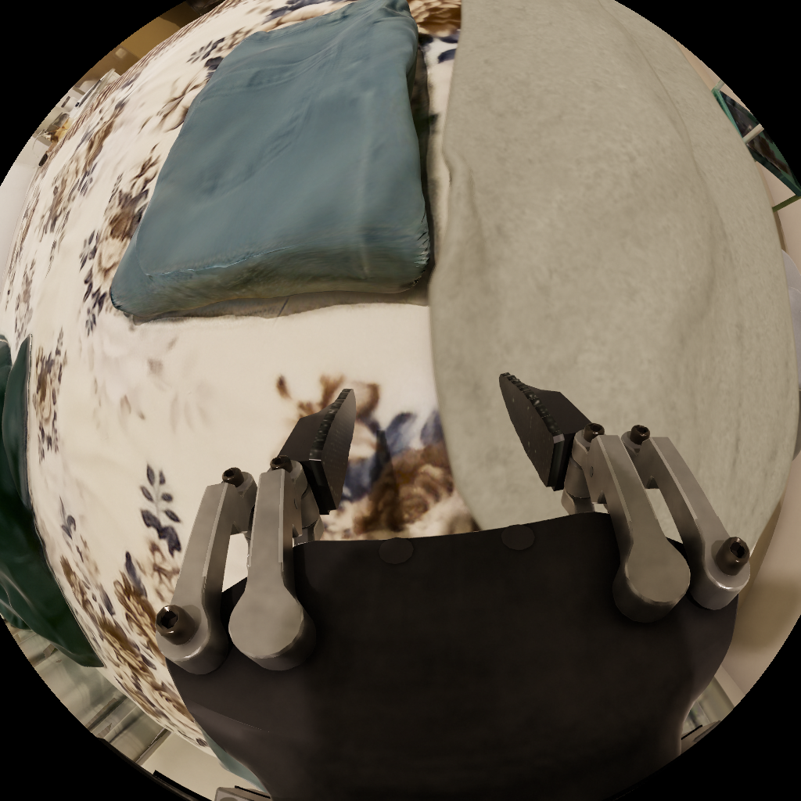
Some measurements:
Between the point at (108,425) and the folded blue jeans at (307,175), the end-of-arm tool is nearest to the folded blue jeans at (307,175).
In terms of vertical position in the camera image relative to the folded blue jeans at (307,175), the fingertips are further down.
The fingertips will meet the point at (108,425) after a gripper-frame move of 12.1 inches to the left, 2.4 inches down and 2.3 inches forward.
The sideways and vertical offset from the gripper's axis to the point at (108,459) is 12.5 inches to the left and 3.8 inches down.
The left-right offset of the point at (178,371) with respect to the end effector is 7.1 inches to the left.
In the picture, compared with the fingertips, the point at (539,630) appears lower.
